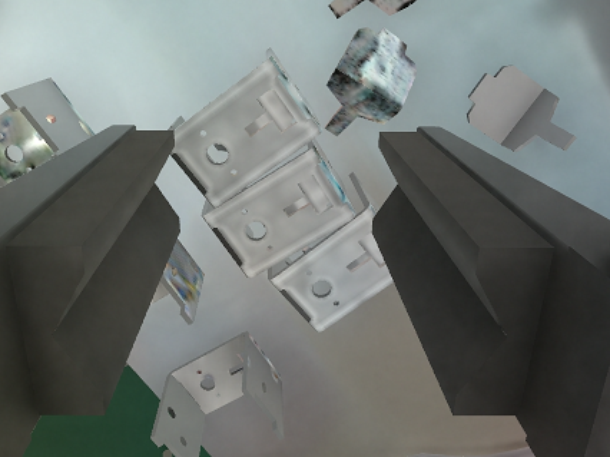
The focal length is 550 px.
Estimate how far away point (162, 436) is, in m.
0.167
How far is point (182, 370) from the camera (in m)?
0.191
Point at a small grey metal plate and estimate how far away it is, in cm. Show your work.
Pixel: (523, 121)
Endpoints: (476, 84), (567, 148)
Apparent size = √((567 − 476)² + (148 − 84)²) = 111 px
Physical size ≈ 3.0 cm
Distance = focal length × physical size ÷ apparent size = 550 × 3.0 ÷ 111 = 14.9 cm
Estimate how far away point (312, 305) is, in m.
0.149
